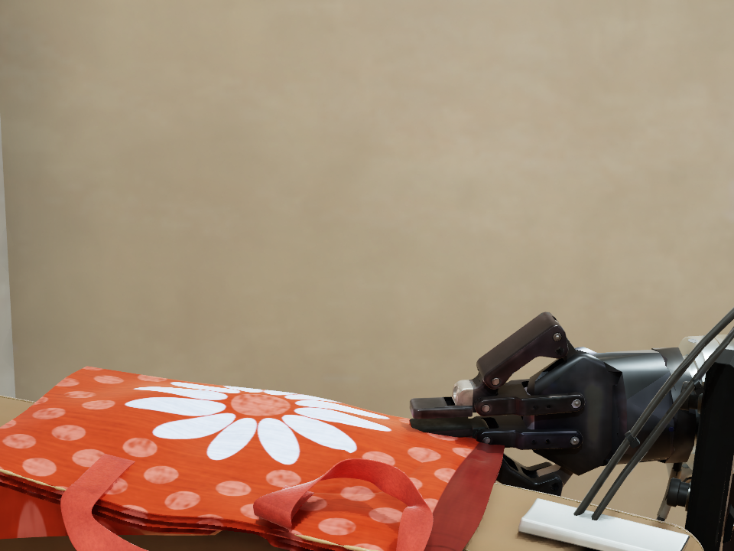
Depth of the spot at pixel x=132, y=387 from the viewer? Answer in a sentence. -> The z-distance from the camera to the spot at pixel x=132, y=387 is 1121mm.
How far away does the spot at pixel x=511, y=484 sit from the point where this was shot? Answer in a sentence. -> The image puts the spot at pixel x=511, y=484 at a depth of 1107mm.
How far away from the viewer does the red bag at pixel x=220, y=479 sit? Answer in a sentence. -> From the look of it, the red bag at pixel x=220, y=479 is 999mm from the camera.
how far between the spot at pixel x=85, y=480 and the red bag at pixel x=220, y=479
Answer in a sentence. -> Going straight from the spot at pixel x=85, y=480 to the red bag at pixel x=220, y=479 covers 78mm.
